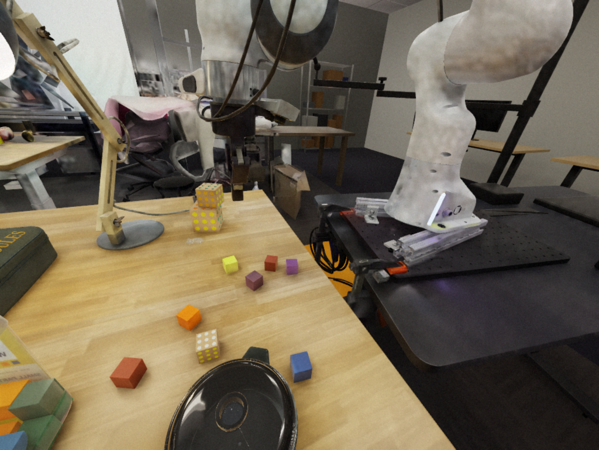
distance from camera to the blue cube at pixel (x=300, y=372): 11.8 in.
lens-to-spot at (x=313, y=314) distance: 16.1 in.
the small puzzle cube at pixel (x=210, y=348) depth (from camera): 12.4 in.
depth at the orange cube at pixel (x=194, y=316): 14.5 in.
the stacked puzzle cube at pixel (x=203, y=218) observed depth: 24.1 in.
distance from camera to the spot at (x=574, y=442): 33.4 in.
